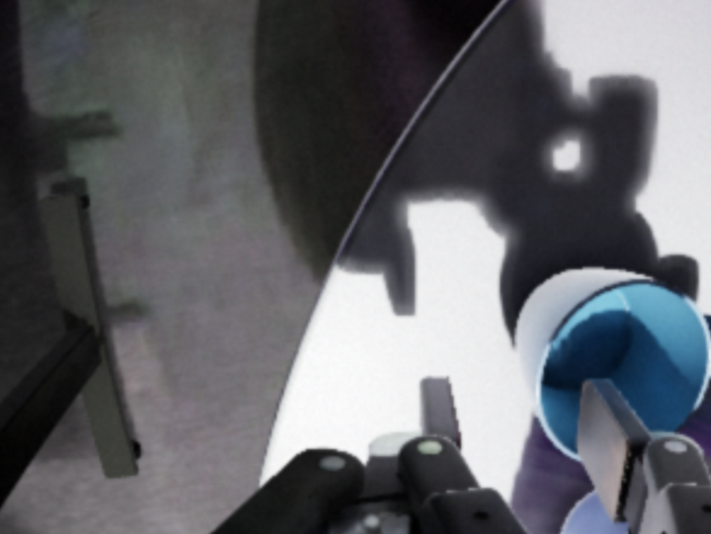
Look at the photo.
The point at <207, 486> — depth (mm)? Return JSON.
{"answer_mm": 1371}

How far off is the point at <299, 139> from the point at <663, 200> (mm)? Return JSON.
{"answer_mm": 1061}

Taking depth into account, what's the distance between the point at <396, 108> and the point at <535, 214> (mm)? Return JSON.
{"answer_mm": 1060}

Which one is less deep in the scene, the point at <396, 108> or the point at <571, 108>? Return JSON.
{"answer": "point at <571, 108>"}

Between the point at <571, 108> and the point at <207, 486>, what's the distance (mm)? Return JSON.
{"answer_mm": 1343}

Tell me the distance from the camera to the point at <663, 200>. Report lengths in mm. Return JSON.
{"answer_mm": 209}

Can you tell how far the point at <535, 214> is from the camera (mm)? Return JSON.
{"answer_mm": 206}

